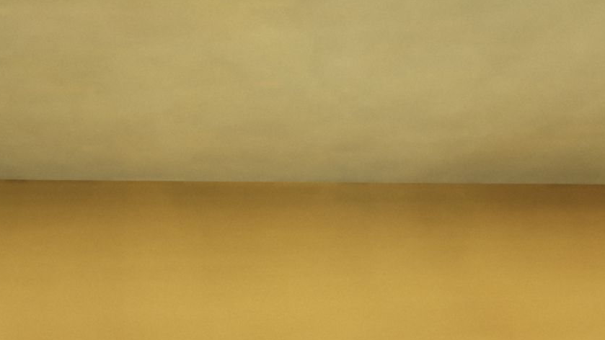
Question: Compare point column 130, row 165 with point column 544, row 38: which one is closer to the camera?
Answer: point column 544, row 38

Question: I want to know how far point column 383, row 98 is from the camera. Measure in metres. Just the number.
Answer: 0.107

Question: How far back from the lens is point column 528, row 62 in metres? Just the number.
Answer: 0.102

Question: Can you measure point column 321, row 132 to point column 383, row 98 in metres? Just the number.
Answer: 0.011

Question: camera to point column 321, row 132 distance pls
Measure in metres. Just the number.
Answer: 0.114

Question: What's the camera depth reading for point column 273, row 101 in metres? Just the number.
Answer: 0.105

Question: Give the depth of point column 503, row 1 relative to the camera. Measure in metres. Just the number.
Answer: 0.090

